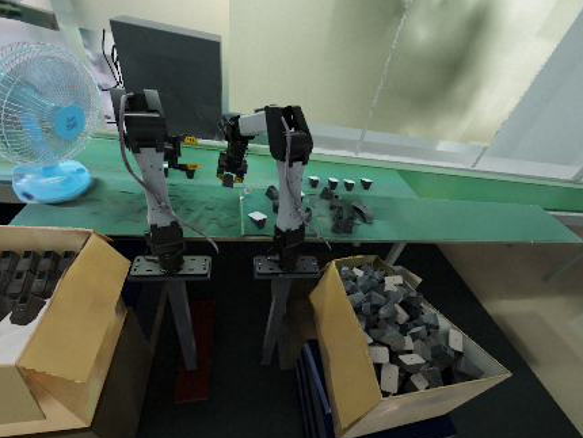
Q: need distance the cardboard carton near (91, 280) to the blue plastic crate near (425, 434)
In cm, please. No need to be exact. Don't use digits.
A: one hundred sixteen centimetres
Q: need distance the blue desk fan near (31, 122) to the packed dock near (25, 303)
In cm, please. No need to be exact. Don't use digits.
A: forty-seven centimetres
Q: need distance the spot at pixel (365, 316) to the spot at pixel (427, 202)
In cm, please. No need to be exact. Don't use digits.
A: seventy-eight centimetres
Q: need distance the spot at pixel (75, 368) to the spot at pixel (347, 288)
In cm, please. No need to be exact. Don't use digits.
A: seventy-two centimetres
